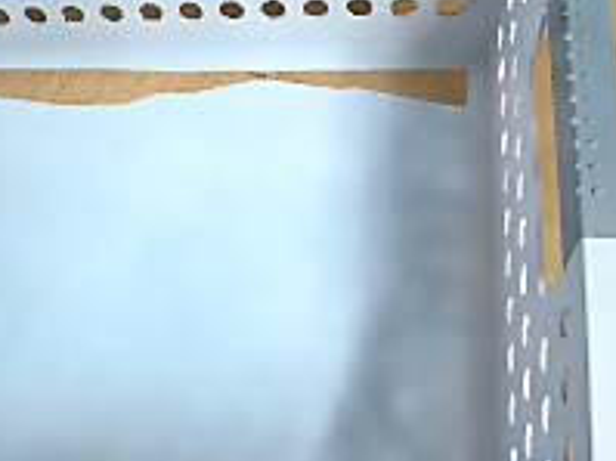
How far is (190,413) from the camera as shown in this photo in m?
0.254

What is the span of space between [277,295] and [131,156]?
0.079m

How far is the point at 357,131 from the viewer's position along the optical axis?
31.3 cm

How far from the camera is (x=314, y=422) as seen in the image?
0.825 ft

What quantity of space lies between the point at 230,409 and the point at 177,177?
0.090 meters

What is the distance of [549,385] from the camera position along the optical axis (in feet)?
0.643

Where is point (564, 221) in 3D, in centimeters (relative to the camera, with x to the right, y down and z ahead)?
(5.3, -0.1, 20.0)

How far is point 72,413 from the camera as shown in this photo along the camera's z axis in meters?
0.255

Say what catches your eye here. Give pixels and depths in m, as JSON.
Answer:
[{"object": "white basket", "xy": [17, 332], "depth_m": 0.272}]

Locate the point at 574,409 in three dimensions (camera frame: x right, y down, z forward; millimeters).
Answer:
(50, 35, 174)

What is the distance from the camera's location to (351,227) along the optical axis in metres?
0.290

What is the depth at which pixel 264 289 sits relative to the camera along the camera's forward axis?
278 mm

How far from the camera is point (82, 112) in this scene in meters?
0.325
